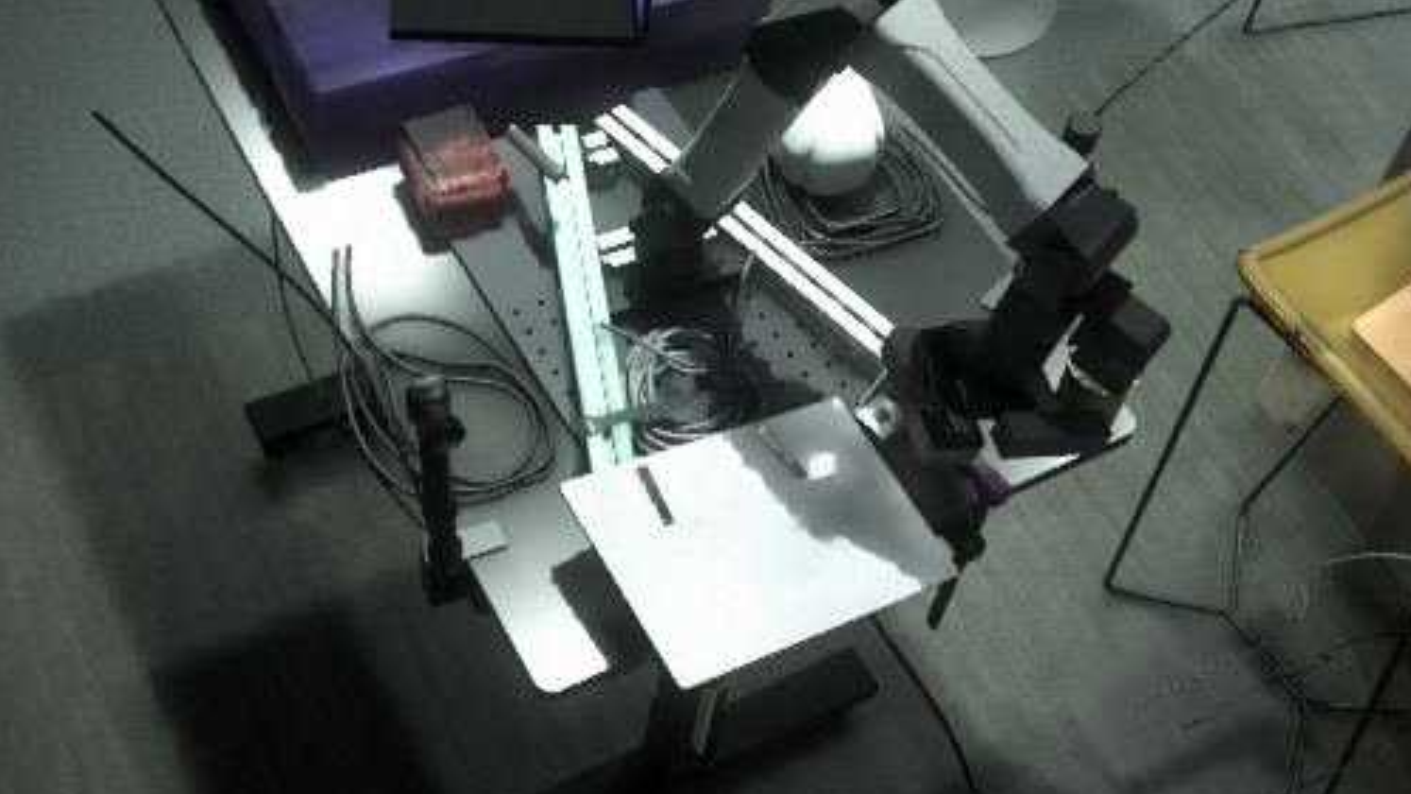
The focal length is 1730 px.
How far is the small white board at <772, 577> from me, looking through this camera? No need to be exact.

About 1.4 m

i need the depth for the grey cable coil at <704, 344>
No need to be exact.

About 1.6 m

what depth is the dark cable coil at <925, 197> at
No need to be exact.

About 1.7 m

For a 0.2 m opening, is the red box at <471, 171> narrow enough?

Yes

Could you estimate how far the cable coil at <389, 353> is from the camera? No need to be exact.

About 1.5 m

